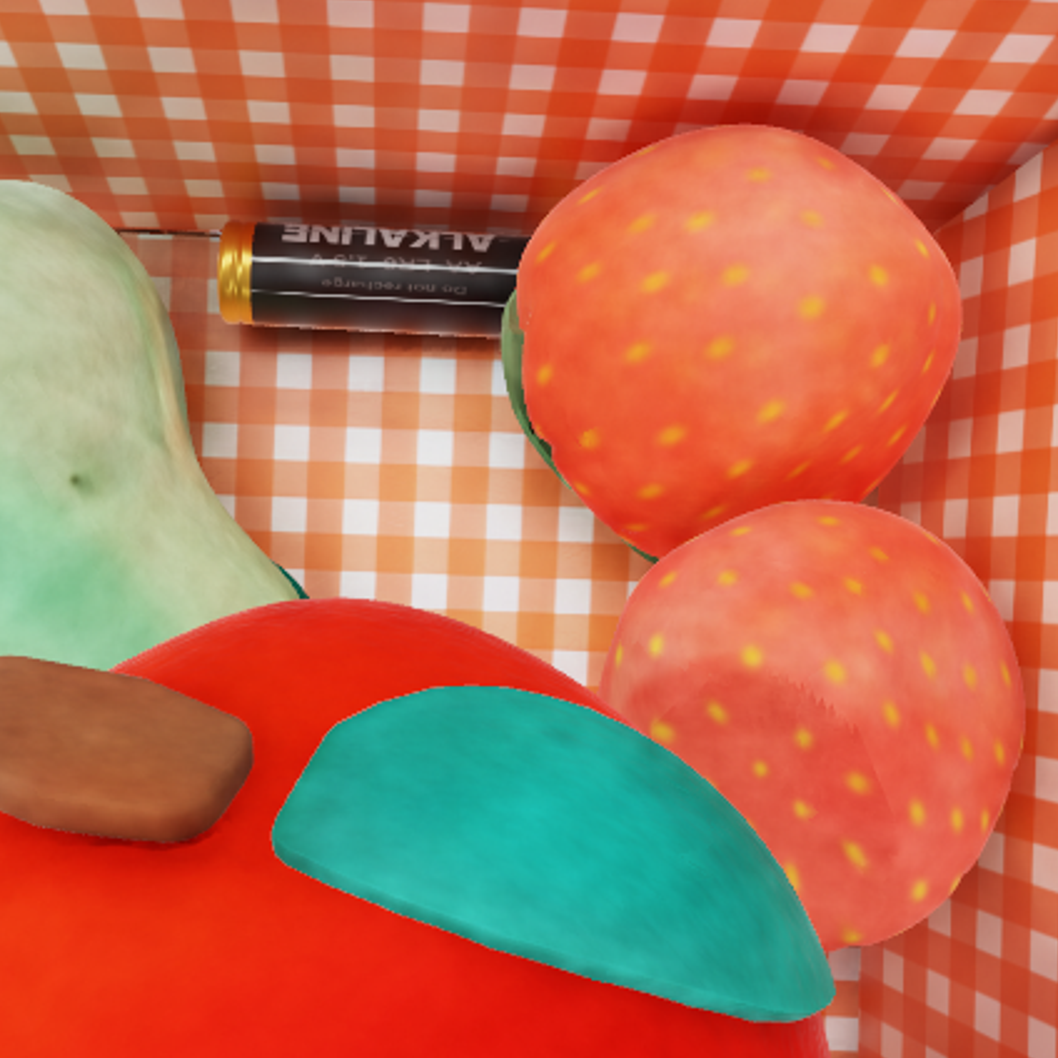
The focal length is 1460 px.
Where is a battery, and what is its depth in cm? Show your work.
Pixel: (320, 275)
Endpoints: (371, 331), (376, 227)
Size in the image = √((376 − 371)² + (331 − 227)²) = 104 px
Real size ≈ 1.4 cm
Distance from the camera = focal length × real size ÷ size in the image = 1460 × 1.4 ÷ 104 = 19.7 cm
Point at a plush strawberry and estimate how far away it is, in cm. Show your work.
Pixel: (709, 338)
Endpoints: (571, 491), (880, 182)
Size in the image = √((880 − 571)² + (491 − 182)²) = 437 px
Real size ≈ 4.9 cm
Distance from the camera = focal length × real size ÷ size in the image = 1460 × 4.9 ÷ 437 = 16.4 cm
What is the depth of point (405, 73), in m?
0.172
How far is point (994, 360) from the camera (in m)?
0.187
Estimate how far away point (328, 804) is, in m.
0.094
